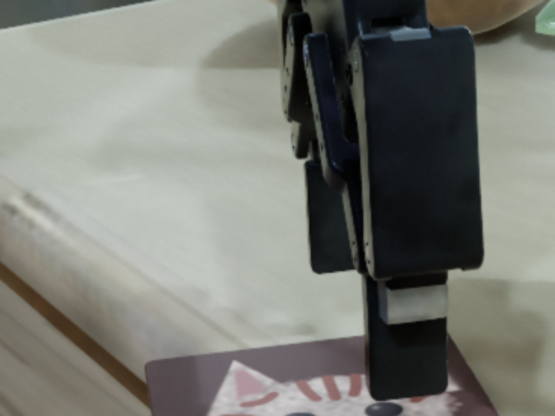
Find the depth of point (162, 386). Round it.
Roughly 0.46 m.

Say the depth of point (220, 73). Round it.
Roughly 0.82 m.

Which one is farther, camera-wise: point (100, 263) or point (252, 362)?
Point (100, 263).

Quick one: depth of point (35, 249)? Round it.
Roughly 0.61 m.

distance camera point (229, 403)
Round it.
Roughly 0.45 m.

